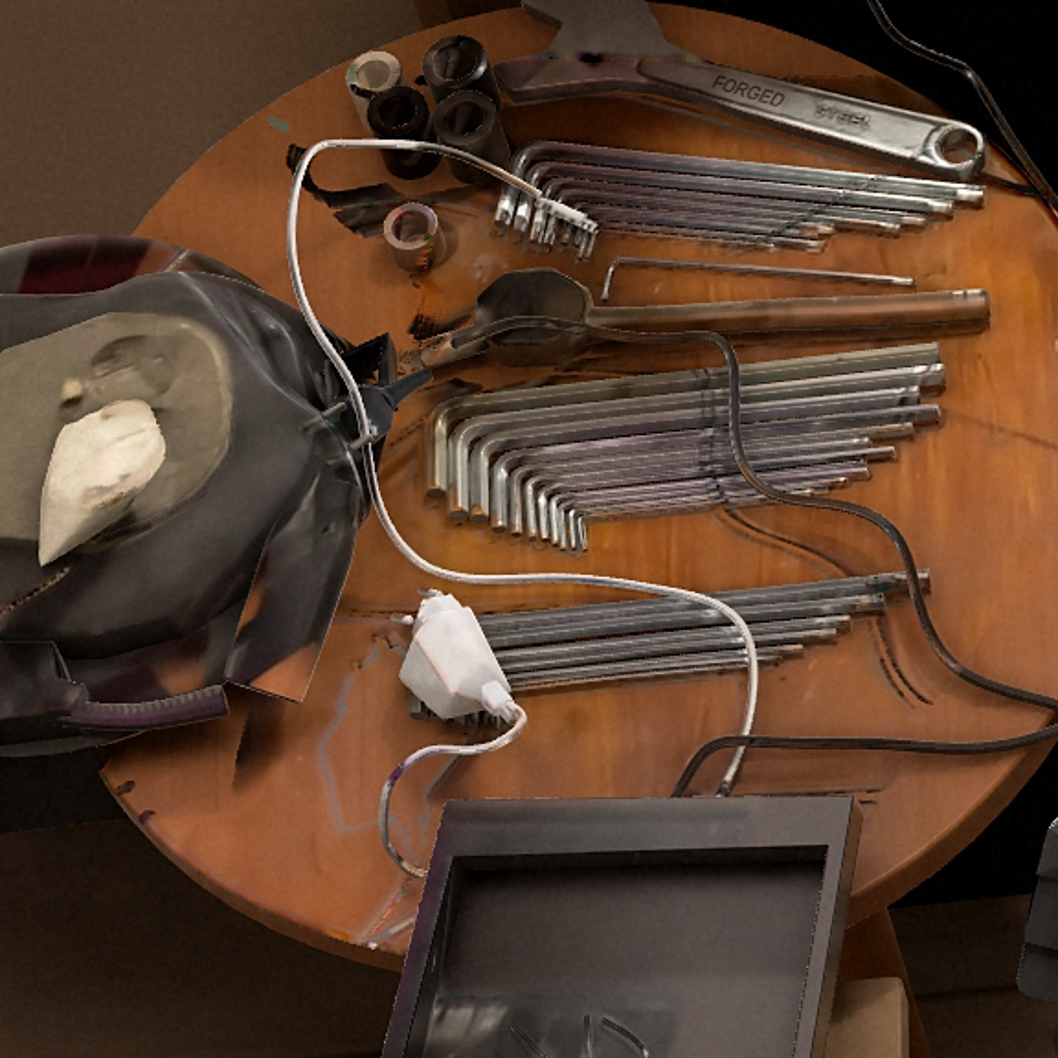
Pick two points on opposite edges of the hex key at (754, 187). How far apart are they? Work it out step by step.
True size: about 20.0 cm
Endpoints: (527, 173), (952, 200)
Size in pixels = sqrt((952 - 527)^2 + (200 - 173)^2) = 426 px
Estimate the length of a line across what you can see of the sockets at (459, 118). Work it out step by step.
True size: about 3.4 cm
Endpoints: (435, 110), (504, 135)
Size in pixels = sqrt((504 - 435)^2 + (135 - 110)^2) = 73 px
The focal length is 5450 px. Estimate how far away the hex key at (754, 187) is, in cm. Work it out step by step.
Depth = focal length * true size / size in pixels = 5450 * 20.0 / 426 = 255.9 cm
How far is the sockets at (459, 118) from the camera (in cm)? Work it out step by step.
Depth = focal length * true size / size in pixels = 5450 * 3.4 / 73 = 253.8 cm
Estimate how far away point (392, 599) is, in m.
2.42
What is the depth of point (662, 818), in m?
2.26
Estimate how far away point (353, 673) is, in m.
2.41
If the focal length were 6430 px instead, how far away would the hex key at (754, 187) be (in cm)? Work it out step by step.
Depth = focal length * true size / size in pixels = 6430 * 20.0 / 426 = 301.9 cm
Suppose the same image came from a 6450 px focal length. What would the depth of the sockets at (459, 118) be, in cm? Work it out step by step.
Depth = focal length * true size / size in pixels = 6450 * 3.4 / 73 = 300.4 cm
